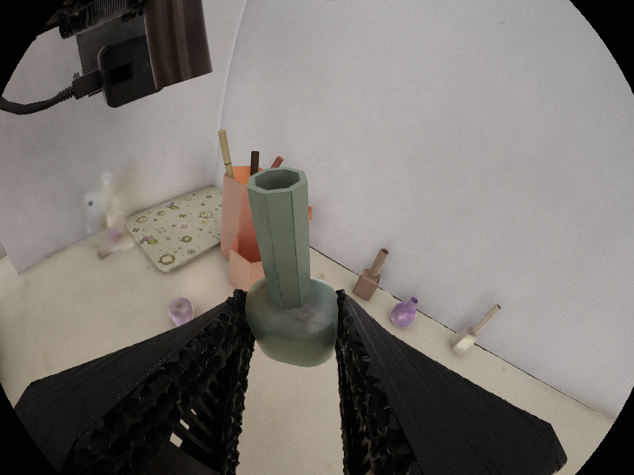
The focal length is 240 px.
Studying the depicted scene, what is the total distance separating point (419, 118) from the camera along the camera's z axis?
227 millimetres

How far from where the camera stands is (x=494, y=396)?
22 mm

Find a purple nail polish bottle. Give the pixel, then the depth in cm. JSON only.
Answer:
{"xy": [405, 313], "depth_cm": 27.5}

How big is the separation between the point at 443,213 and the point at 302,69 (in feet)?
0.854

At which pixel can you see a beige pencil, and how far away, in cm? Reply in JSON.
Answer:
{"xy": [221, 136], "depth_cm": 20.8}

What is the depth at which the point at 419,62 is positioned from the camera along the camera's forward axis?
0.199 m

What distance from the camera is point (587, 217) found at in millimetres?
147

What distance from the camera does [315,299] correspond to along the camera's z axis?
72 millimetres

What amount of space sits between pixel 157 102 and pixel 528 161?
481mm

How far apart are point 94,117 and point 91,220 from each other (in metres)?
0.151

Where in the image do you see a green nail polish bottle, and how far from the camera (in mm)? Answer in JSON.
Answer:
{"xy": [303, 319], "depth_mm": 67}

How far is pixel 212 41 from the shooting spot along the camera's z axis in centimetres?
26.5

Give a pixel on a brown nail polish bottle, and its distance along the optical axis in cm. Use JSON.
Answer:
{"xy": [365, 280], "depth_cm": 29.7}

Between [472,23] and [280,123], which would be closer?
[472,23]

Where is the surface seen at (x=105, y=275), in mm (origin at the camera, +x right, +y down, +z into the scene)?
(-268, 47, 218)

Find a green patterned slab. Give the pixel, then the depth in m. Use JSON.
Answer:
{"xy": [188, 217], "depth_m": 0.348}

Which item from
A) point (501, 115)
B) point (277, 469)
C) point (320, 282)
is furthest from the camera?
point (501, 115)

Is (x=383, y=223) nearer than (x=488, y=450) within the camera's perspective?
No

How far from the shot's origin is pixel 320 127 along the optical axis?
294 mm

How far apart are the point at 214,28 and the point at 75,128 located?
25.4 cm

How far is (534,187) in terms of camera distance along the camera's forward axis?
18.1 cm

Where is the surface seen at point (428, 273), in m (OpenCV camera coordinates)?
(0.148, 0.048, 0.292)
